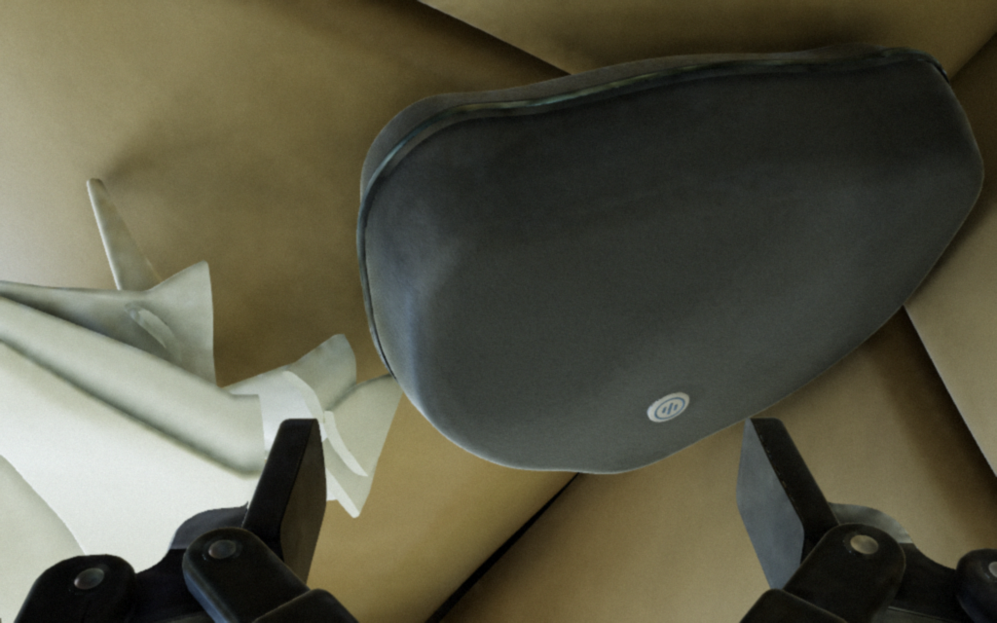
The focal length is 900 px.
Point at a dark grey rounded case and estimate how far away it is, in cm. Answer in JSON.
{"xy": [698, 186], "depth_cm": 32.8}
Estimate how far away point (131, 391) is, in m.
0.321
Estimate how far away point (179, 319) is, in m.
0.349
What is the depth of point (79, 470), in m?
0.349
